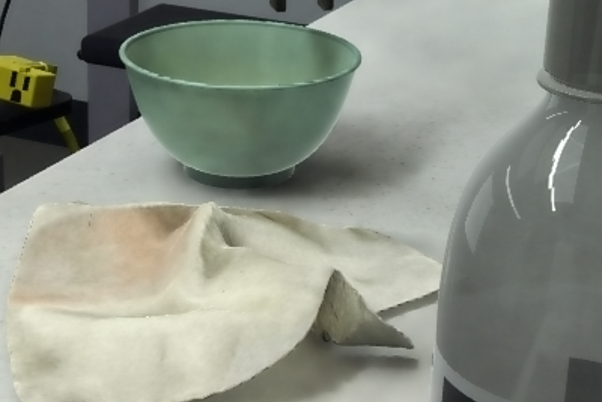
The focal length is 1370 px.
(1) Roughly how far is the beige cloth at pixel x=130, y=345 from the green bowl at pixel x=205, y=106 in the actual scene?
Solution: approx. 221 mm
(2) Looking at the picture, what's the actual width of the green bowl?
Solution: approx. 139 mm
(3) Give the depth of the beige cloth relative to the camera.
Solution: approx. 707 mm
